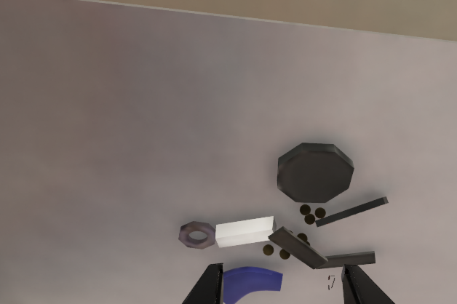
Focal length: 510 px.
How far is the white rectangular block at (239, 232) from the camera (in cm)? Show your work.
Physical span ~ 1.9 cm
Edges: (215, 236), (276, 227)
Span in pixels = sqrt((276 - 215)**2 + (236 - 227)**2) = 62 px
Distance = focal length * physical span / span in pixels = 510 * 1.9 / 62 = 15.6 cm
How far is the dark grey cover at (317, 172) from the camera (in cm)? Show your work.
Physical span ~ 2.1 cm
Edges: (277, 172), (352, 172)
Span in pixels = 352 - 277 = 75 px
Distance = focal length * physical span / span in pixels = 510 * 2.1 / 75 = 14.3 cm
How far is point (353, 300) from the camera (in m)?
0.115
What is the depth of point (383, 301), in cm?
11.1
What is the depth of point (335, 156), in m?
0.137
